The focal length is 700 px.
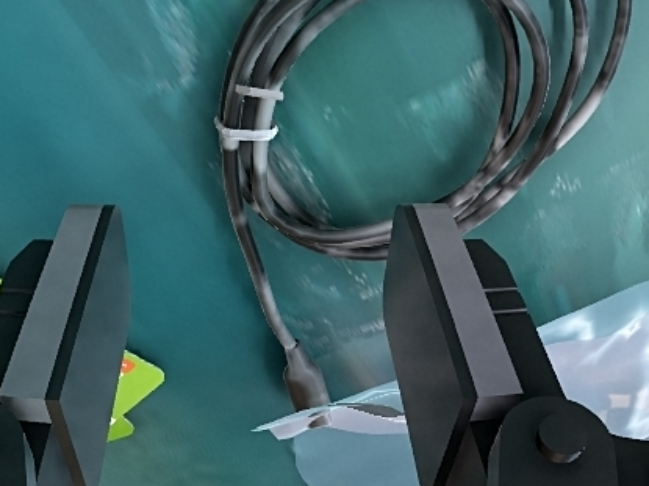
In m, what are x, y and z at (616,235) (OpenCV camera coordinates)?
(0.085, -0.001, 0.191)

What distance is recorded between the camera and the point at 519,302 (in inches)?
3.43

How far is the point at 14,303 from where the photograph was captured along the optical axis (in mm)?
80

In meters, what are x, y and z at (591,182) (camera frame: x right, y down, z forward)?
(0.072, -0.015, 0.178)

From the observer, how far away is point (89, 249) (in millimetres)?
84

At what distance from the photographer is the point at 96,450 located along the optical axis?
80mm

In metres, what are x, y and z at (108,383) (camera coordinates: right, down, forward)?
(-0.028, 0.019, 0.088)

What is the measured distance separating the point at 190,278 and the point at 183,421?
6.5 centimetres

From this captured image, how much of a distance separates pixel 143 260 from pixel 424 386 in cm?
11.6

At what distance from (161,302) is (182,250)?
20mm

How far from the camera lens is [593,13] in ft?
0.48

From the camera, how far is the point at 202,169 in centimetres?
16.6

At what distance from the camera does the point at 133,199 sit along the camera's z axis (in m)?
0.17

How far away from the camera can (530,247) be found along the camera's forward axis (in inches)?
7.50

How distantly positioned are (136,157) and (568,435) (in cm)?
12.7

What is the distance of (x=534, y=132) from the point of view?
0.17 meters
